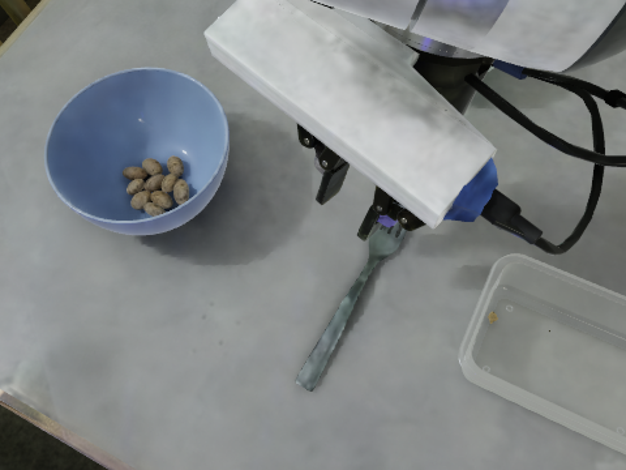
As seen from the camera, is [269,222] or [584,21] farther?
[269,222]

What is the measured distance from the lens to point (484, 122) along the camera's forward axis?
23.11 inches

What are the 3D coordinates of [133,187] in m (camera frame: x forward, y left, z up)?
(0.538, 0.158, 0.042)

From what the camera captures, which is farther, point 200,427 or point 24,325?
point 24,325

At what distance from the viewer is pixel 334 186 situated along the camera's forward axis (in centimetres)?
44.6

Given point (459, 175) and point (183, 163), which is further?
point (183, 163)

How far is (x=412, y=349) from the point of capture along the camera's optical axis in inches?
19.50

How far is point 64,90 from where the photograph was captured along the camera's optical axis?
60.7cm

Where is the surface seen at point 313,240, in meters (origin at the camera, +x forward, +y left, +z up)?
(0.536, 0.000, -0.005)

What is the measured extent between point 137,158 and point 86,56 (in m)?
0.15

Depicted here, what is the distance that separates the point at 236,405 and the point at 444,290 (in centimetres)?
19.1

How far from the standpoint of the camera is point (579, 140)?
57.8 cm

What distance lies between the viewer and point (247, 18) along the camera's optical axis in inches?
10.79

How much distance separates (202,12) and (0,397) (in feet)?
1.39

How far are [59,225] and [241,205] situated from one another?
0.541 feet

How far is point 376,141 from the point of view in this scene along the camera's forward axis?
0.25 m

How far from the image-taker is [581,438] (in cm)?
46.8
